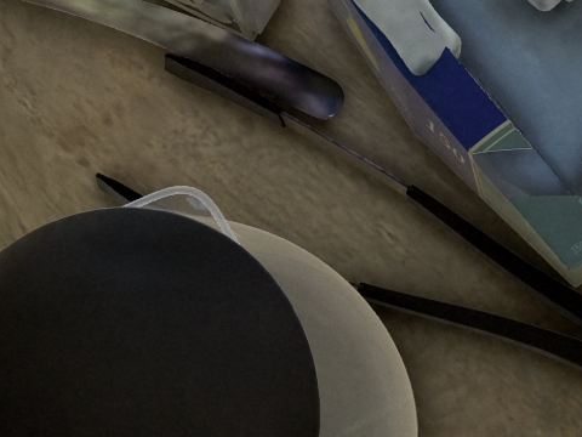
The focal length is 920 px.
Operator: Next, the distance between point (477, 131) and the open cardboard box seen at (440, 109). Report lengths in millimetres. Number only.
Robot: 18
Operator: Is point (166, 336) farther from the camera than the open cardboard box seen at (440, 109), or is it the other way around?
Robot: open cardboard box seen at (440, 109)
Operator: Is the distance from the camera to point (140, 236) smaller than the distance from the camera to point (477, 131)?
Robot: yes
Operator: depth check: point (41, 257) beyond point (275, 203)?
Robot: no
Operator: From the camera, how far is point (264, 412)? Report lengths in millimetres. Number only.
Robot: 229
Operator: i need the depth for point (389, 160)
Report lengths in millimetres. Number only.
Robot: 444
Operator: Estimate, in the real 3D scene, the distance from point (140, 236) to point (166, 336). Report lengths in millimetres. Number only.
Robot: 32
